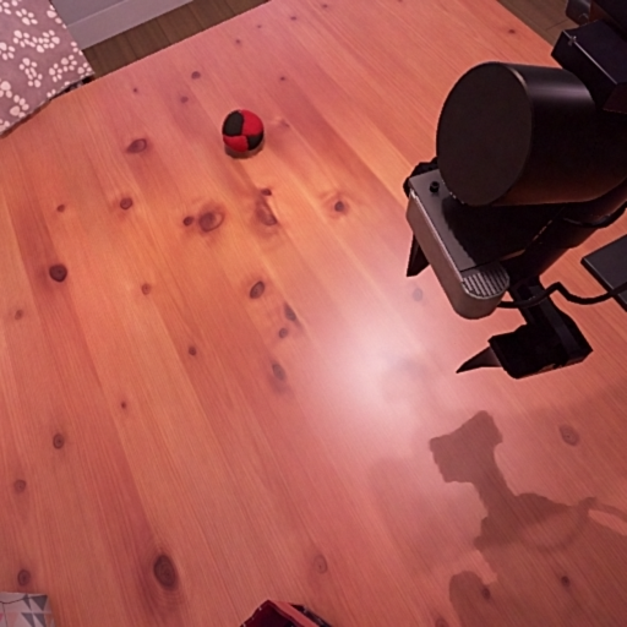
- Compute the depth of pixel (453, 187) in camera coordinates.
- 0.270 m
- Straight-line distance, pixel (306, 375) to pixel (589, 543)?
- 0.316 m
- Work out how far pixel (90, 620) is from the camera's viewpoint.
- 0.539 m
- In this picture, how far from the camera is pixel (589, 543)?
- 0.505 m
